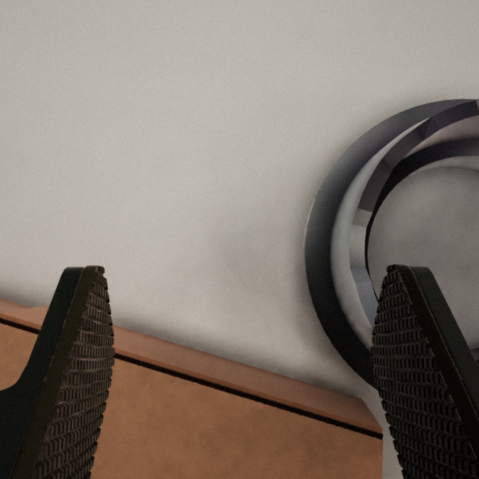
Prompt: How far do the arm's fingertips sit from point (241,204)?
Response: 0.160m

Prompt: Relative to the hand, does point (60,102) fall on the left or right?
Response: Left

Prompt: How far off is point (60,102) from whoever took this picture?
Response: 0.263m

